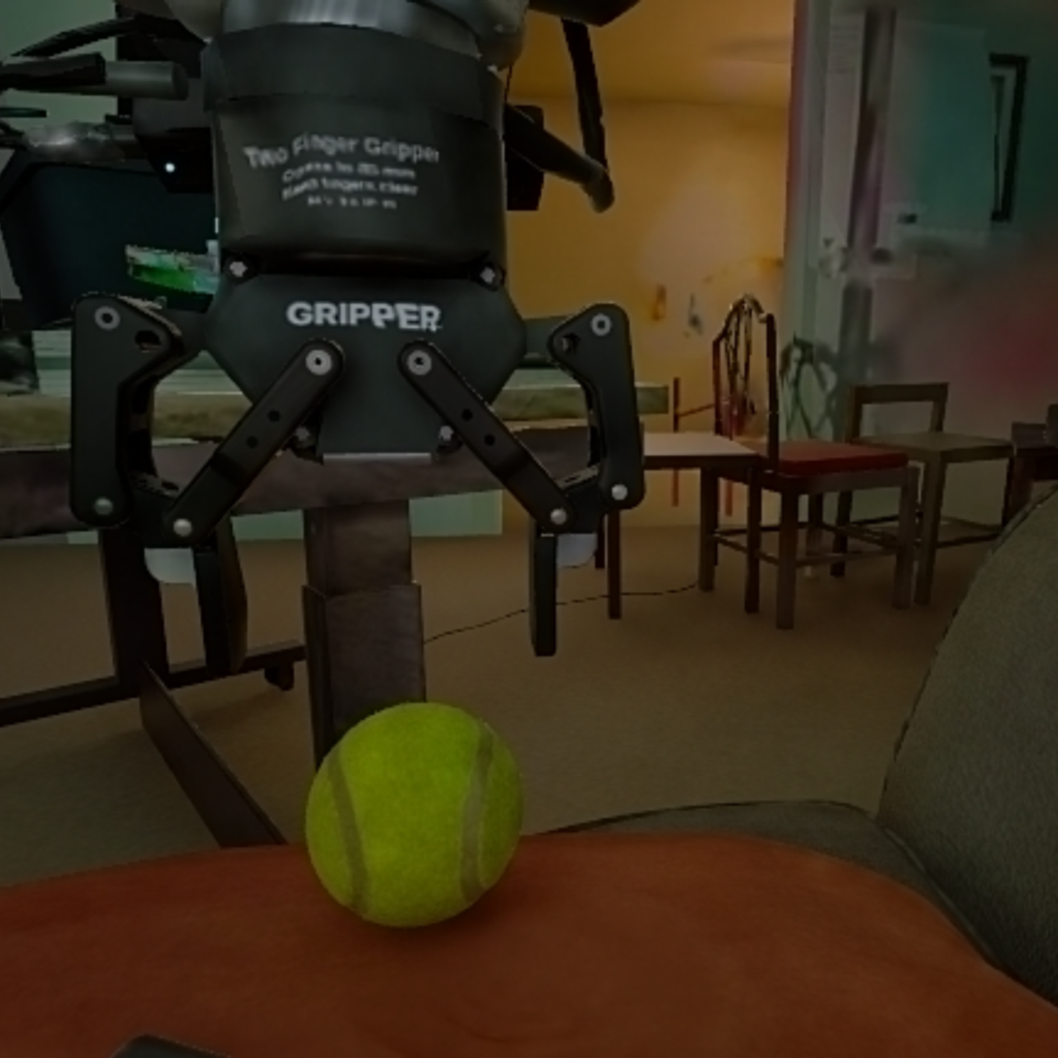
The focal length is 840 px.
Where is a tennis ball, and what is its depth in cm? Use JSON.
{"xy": [395, 816], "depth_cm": 22.4}
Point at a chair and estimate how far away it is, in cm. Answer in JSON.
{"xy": [802, 473], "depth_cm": 215.3}
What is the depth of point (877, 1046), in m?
0.203
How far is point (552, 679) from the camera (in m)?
1.881
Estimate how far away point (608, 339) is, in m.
0.234
